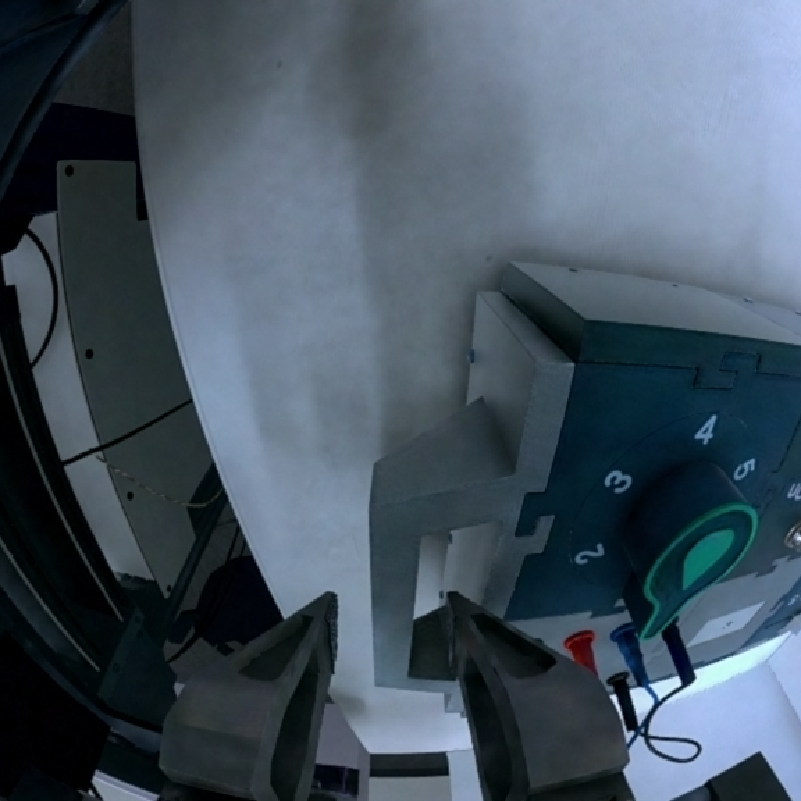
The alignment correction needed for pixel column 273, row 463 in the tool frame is 6.1 cm left and 1.4 cm up.
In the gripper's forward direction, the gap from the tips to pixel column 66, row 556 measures 8.8 cm.
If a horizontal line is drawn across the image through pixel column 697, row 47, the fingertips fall below it.
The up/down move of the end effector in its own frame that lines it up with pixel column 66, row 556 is 6.9 cm down.
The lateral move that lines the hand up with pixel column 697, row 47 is 14.1 cm right.
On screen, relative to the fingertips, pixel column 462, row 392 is higher.
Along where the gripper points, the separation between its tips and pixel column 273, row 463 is 9.2 cm.
